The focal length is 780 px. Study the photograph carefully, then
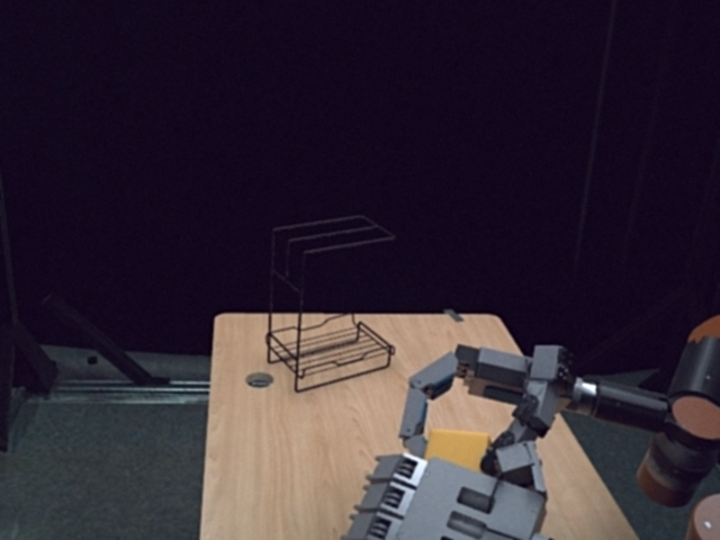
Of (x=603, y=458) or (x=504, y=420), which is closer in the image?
(x=504, y=420)

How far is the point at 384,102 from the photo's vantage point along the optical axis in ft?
7.877

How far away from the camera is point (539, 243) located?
259.5 cm

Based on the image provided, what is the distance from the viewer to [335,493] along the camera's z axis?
1112 mm

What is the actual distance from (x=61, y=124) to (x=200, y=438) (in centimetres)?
103.8

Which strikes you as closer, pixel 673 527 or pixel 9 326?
pixel 673 527

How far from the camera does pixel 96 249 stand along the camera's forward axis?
2.541m

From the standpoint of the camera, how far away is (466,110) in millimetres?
2437

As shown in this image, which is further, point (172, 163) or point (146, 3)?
point (172, 163)

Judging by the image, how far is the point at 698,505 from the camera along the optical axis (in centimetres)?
57.5

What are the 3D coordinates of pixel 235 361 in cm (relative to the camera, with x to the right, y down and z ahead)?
(-22.6, 16.7, 141.3)

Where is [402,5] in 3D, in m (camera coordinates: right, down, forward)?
(0.124, -0.779, 2.285)

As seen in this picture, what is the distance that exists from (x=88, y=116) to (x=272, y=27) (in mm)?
638

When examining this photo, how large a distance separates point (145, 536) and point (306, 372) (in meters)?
0.785

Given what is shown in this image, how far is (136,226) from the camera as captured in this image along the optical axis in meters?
2.475

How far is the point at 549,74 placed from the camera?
2.358 meters

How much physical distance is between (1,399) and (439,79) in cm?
157.2
